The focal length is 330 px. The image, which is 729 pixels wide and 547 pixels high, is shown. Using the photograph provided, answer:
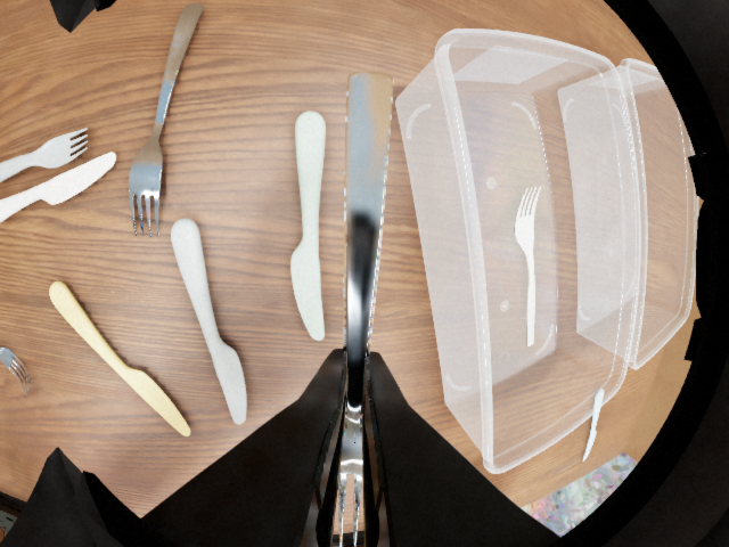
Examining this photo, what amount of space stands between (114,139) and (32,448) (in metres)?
0.34

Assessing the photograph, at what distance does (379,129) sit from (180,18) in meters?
0.23

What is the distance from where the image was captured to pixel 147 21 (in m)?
0.17

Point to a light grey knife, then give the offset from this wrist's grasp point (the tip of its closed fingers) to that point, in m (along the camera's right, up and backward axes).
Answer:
(181, 228), offset (-0.124, 0.060, -0.103)

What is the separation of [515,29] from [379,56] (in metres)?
0.17

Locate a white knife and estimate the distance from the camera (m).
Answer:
(87, 176), 0.177 m

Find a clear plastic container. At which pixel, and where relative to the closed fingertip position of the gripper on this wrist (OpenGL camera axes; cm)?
[529, 129], offset (16.2, 16.9, -17.2)

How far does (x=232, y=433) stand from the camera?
0.834 ft

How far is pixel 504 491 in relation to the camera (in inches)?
15.24

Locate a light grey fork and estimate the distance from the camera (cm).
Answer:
(41, 156), 15.9 cm

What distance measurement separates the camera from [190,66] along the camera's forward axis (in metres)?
0.19

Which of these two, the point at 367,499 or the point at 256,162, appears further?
the point at 256,162

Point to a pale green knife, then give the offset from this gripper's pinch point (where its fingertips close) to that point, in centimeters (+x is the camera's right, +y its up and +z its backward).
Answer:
(308, 305), offset (-4.0, 0.5, -14.4)

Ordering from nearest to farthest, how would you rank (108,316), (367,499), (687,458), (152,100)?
(687,458) < (367,499) < (152,100) < (108,316)

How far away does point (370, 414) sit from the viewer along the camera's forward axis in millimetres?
61

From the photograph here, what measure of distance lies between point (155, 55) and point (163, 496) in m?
0.41

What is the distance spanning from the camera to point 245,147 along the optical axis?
0.21 meters

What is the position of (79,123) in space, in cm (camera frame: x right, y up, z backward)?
(-22.0, 11.6, -17.0)

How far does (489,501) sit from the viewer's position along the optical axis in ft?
0.12

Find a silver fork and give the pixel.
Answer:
[374,123]

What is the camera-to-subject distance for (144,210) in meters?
0.20

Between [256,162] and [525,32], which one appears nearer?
[256,162]

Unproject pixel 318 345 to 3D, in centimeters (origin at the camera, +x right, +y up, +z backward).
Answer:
(-3.7, -5.8, -26.0)
